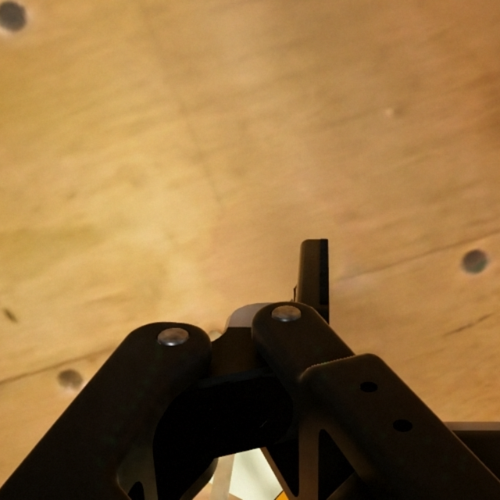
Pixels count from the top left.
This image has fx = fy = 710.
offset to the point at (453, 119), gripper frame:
right: 1.4 centimetres, up: 1.7 centimetres, forward: 8.2 centimetres
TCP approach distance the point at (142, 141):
8.0 centimetres
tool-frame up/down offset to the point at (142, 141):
up: 1.0 centimetres
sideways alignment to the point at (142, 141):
left: 9.0 centimetres
